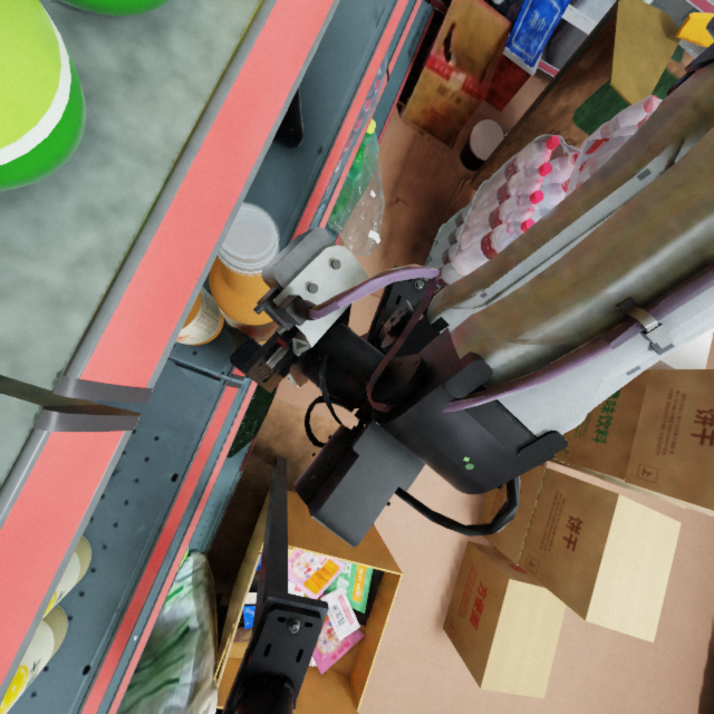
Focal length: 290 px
The z-distance from the camera to the snack packet at (347, 624) is 94.2 cm.
The surface at (438, 691) has a depth from the camera of 133.5 cm.
The distance from the camera to the surface at (262, 362) comes out to 20.1 cm.
Seen from the camera, the surface at (514, 373) lies at a depth of 12.4 cm.
Looking at the surface at (527, 363) and the surface at (339, 399), the one further back is the surface at (339, 399).
Between the surface at (681, 152) and the surface at (219, 440), the nearer to the camera turns out to be the surface at (681, 152).
In the real scene, the snack packet at (347, 624) and the surface at (514, 373) are separated by 120.2 cm, point to point.
